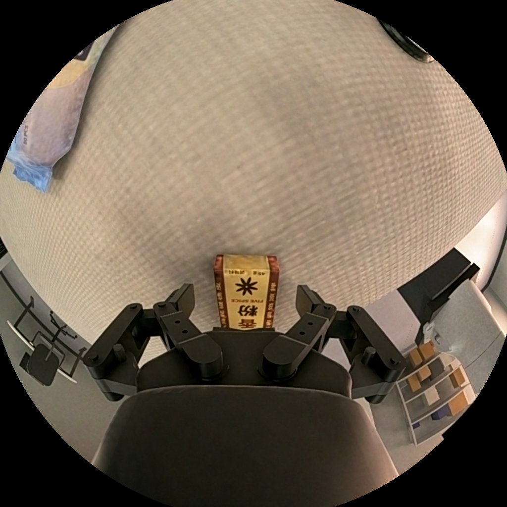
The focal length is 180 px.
the spot at pixel x=441, y=316 distance along gripper axis: 2.2 centimetres.
shift to point the gripper at the spot at pixel x=265, y=307: Right by 1.9 centimetres, down by 1.9 centimetres.
fingertip-to-spot at pixel x=255, y=311 lateral offset: Right by 0.9 centimetres.
axial distance tip to the spot at pixel x=255, y=311: 1.1 centimetres.
end effector centering move for the spot at pixel x=441, y=316: Right by 37.8 centimetres, down by 9.9 centimetres.
Hand cam up/down from the tool axis for the spot at pixel x=255, y=311: Down.
the spot at pixel x=265, y=307 z-depth: 16.6 centimetres.
